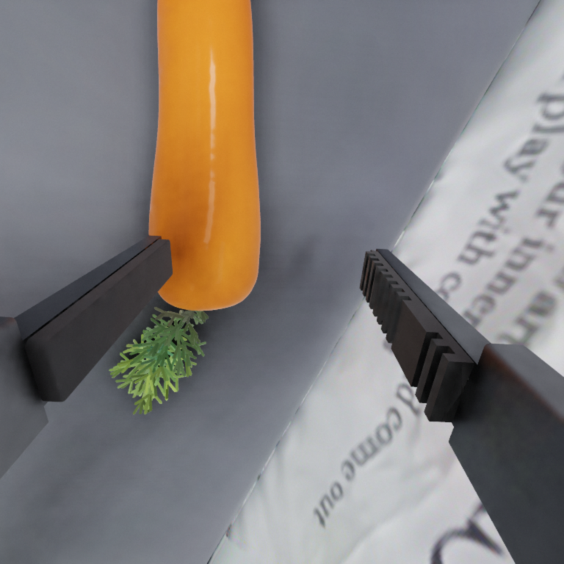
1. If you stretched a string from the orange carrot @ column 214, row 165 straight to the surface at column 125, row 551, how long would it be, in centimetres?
Around 25.7 centimeters.
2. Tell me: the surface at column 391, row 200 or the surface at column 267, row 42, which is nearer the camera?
The surface at column 267, row 42.
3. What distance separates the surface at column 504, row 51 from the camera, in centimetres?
Around 15.1 centimeters.
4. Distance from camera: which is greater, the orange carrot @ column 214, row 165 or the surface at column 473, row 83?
The surface at column 473, row 83.
